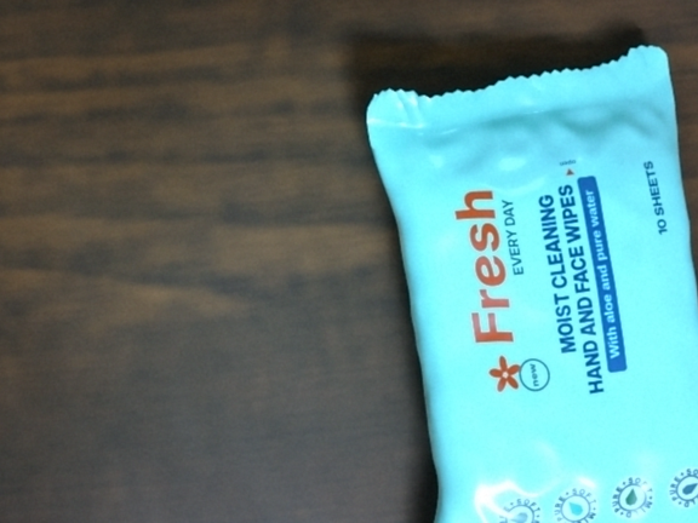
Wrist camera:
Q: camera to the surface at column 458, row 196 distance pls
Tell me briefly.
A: That's 253mm.
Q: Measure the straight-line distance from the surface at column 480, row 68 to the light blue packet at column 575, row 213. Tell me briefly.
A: Estimated: 53mm.
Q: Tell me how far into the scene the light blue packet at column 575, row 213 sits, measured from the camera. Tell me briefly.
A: Maybe 254mm.
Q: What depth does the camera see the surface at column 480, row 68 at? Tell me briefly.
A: Approximately 284mm.
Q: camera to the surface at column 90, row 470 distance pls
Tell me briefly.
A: 271mm.
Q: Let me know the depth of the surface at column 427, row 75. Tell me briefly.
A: Close to 283mm.
